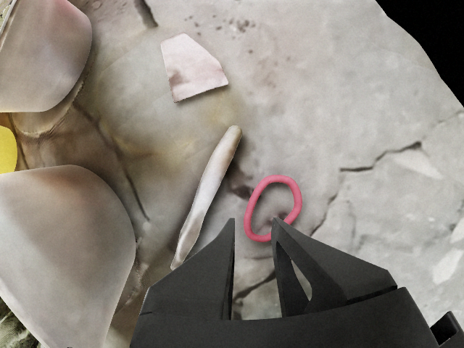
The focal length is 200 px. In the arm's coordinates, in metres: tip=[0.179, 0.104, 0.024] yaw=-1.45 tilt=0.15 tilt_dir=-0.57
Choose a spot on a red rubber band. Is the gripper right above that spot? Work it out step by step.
Red rubber band: at (285, 179)
Spot straight below the gripper: (248, 212)
Error right in the picture ≈ 0.023 m
Error up in the picture ≈ 0.023 m
Picture right, in the arm's axes = (cos(yaw), sin(yaw)) = (cos(-1.45), sin(-1.45)) = (0.121, -0.993)
Picture up, in the arm's axes = (-sin(yaw), cos(yaw)) = (0.993, 0.121)
Move = error right · picture right + error up · picture up = 0.023 · (0.121, -0.993) + 0.023 · (0.993, 0.121) = (0.026, -0.020) m
Target = tip + move = (0.179, 0.104) + (0.026, -0.020) = (0.205, 0.084) m
Distance to move = √(0.026² + (-0.020)²) = 0.033 m
Lined up (within 0.02 m)? 0.033 ≥ 0.02, so no
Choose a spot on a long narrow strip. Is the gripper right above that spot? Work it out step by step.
Long narrow strip: at (188, 230)
Spot straight below the gripper: (248, 212)
Error right in the picture ≈ -0.041 m
Error up in the picture ≈ -0.010 m
Picture right, in the arm's axes = (cos(yaw), sin(yaw)) = (cos(-1.45), sin(-1.45)) = (0.121, -0.993)
Picture up, in the arm's axes = (-sin(yaw), cos(yaw)) = (0.993, 0.121)
Move = error right · picture right + error up · picture up = -0.041 · (0.121, -0.993) + (-0.010) · (0.993, 0.121) = (-0.015, 0.040) m
Target = tip + move = (0.179, 0.104) + (-0.015, 0.040) = (0.164, 0.144) m
Distance to move = √((-0.015)² + 0.040²) = 0.043 m
Lined up (within 0.02 m)? 0.043 ≥ 0.02, so no
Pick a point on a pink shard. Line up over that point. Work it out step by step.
Pink shard: at (195, 63)
Spot straight below the gripper: (248, 212)
Error right in the picture ≈ -0.033 m
Error up in the picture ≈ 0.097 m
Picture right, in the arm's axes = (cos(yaw), sin(yaw)) = (cos(-1.45), sin(-1.45)) = (0.121, -0.993)
Picture up, in the arm's axes = (-sin(yaw), cos(yaw)) = (0.993, 0.121)
Move = error right · picture right + error up · picture up = -0.033 · (0.121, -0.993) + 0.097 · (0.993, 0.121) = (0.092, 0.045) m
Target = tip + move = (0.179, 0.104) + (0.092, 0.045) = (0.271, 0.149) m
Distance to move = √(0.092² + 0.045²) = 0.102 m
Lined up before moving (within 0.02 m)? 0.102 ≥ 0.02, so no
